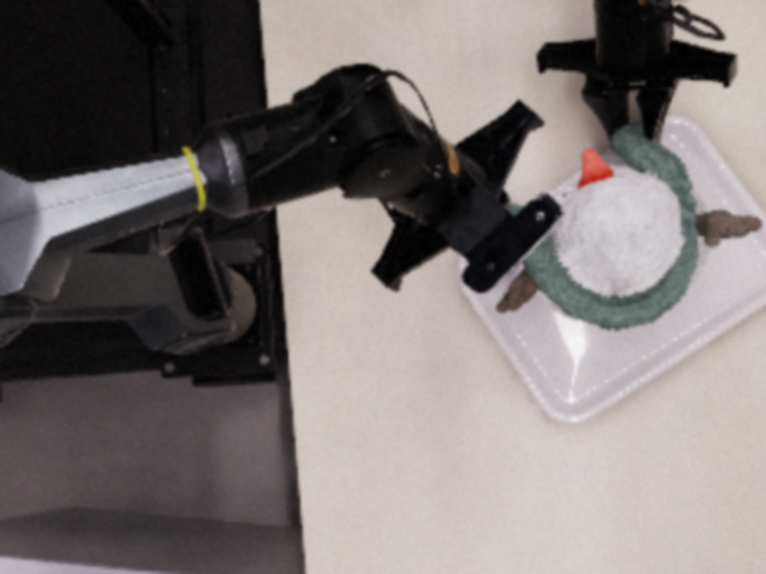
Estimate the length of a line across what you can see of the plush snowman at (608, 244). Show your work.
Actual span ≈ 10.0 cm
Edges: (592, 290), (636, 170)
Apparent span = √((636 − 592)² + (290 − 170)²) = 128 px
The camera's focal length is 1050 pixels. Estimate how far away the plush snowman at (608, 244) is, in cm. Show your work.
Distance from the camera = focal length × actual span / apparent span = 1050 × 10.0 / 128 = 82.0 cm
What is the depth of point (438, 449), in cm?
100.5
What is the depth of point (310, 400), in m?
1.027
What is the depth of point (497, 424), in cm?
99.7
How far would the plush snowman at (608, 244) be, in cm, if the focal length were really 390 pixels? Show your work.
Distance from the camera = focal length × actual span / apparent span = 390 × 10.0 / 128 = 30.5 cm
